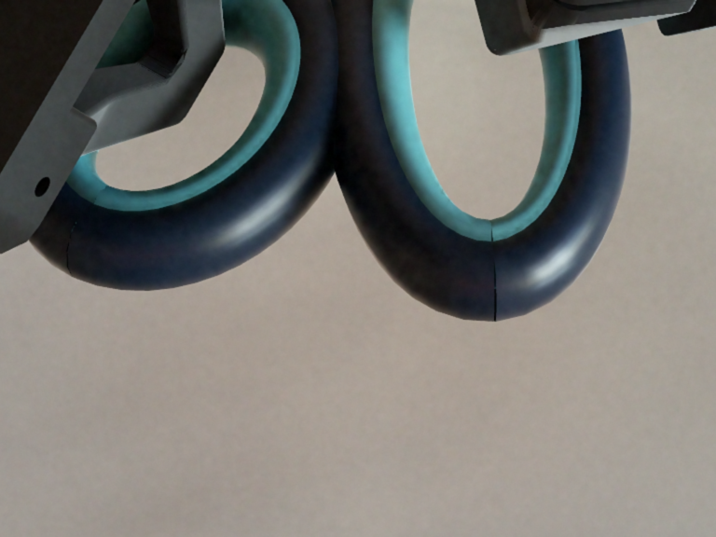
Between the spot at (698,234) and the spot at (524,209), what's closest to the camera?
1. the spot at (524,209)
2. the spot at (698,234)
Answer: 1
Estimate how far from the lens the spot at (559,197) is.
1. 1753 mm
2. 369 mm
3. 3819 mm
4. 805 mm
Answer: 2
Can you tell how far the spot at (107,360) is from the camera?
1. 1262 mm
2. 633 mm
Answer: 2
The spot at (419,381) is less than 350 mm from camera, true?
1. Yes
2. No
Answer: 2
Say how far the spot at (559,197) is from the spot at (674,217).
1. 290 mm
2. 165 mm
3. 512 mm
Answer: 1
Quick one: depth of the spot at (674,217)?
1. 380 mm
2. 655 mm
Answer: 2
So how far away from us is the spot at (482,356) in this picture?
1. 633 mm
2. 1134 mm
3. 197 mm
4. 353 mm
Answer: 1
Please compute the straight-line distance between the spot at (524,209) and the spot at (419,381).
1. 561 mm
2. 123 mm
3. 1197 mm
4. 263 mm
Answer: 4
